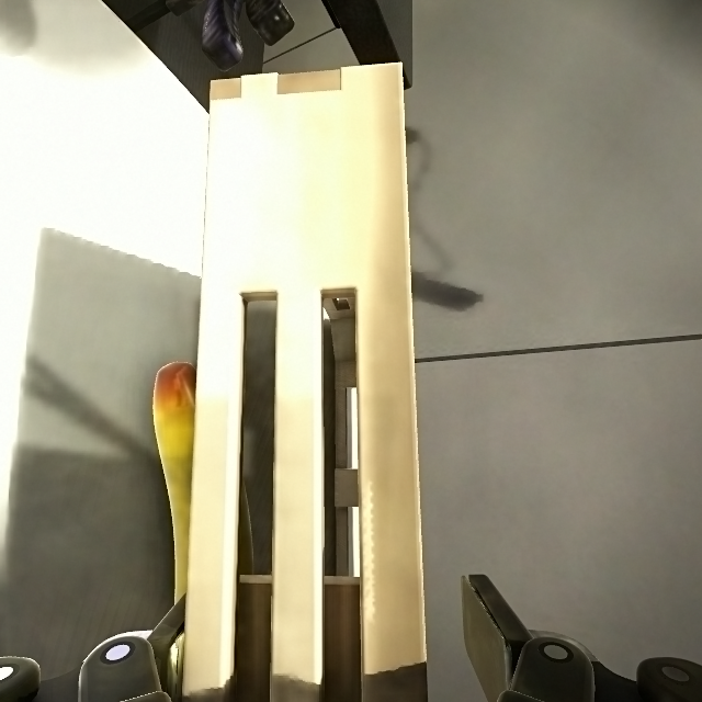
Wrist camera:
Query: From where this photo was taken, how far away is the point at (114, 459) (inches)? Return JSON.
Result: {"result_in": 7.3}
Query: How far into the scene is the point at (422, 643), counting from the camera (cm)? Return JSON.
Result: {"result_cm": 8.8}
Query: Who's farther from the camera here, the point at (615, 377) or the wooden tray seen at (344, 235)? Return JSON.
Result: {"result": "point at (615, 377)"}
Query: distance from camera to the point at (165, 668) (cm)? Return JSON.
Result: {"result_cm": 8.8}
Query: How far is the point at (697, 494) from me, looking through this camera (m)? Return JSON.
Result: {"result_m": 0.780}
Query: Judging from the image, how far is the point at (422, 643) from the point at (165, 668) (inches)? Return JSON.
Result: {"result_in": 2.1}
